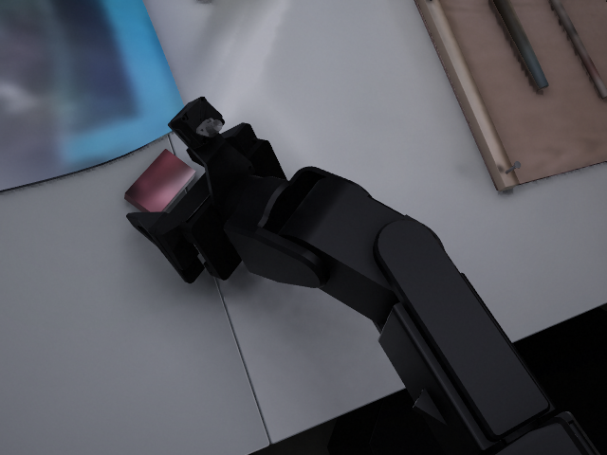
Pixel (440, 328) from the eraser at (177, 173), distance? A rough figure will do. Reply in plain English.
~30 centimetres
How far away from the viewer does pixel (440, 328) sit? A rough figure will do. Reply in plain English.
About 41 centimetres.
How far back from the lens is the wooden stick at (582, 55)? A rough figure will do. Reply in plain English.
The depth is 81 centimetres.
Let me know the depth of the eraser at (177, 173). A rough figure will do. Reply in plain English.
Close to 60 centimetres.
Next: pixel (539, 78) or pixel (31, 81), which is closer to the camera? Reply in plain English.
Should be pixel (31, 81).
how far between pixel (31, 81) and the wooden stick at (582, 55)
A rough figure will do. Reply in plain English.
62 centimetres or so.
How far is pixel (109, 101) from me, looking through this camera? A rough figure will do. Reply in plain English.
Looks like 61 centimetres.
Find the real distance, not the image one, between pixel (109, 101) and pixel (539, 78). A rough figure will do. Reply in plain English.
Estimated: 48 centimetres.
